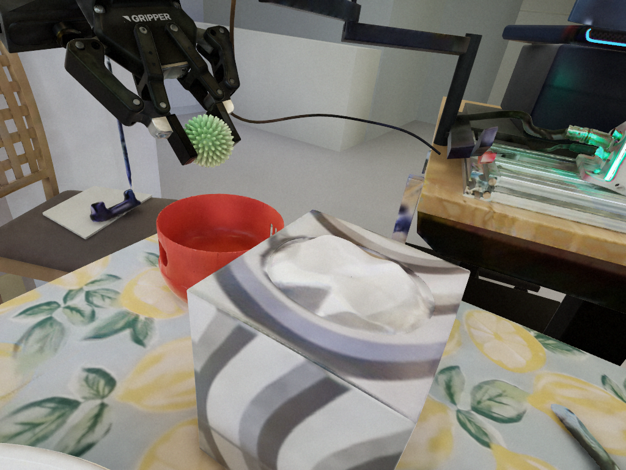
Is the striped tissue box near (375, 327) more distant from the camera than 300 mm? Write 1 for yes and 0 for no.
Answer: 0
Relative to the camera, is pixel (22, 177) nearer than the steel spoon near (600, 453)? Write 1 for yes and 0 for no.
Answer: 0
how far pixel (44, 144) from the green spiky ball near (211, 149)
Give it in millimeters. Number only.
Answer: 1110
What is the distance between the camera and the green spiky ball near (211, 149), in millimeters? Number only.
Answer: 288
What distance separates the striped tissue box near (375, 327) from the steel spoon near (600, 453), in millimeters? Number only.
Answer: 229
Which lies at the greater depth: pixel (381, 421) or pixel (44, 144)?
Answer: pixel (44, 144)
How much distance lies between pixel (615, 146) and pixel (496, 199), point to point, in millimeters? Number only.
Answer: 198
Tell me the distance from the viewpoint to pixel (615, 146). Give it in millimeters. Number only.
Answer: 511
